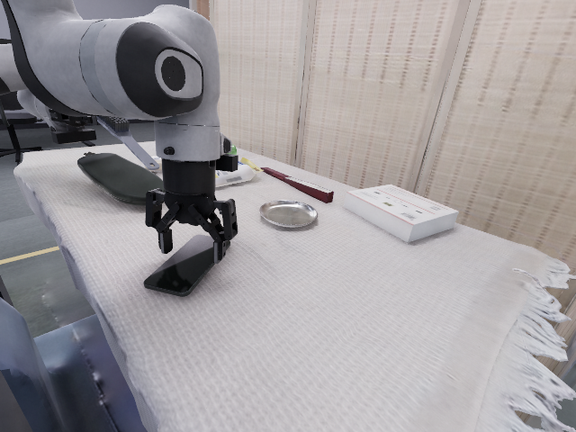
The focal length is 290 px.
- pixel (504, 119) farther than pixel (19, 70) by: 48.7cm
- Distance (the dark red case at (319, 191), the black smartphone at (195, 263)): 41.6cm
- pixel (355, 101) depth (from camera): 99.9cm
- estimated depth of the white box at (405, 211): 65.1cm
- distance from camera to the dish at (295, 217): 67.7cm
- the dark red case at (319, 191) distance to camera: 78.3cm
- more distant: pixel (566, 168) or the black smartphone at (195, 263): pixel (566, 168)
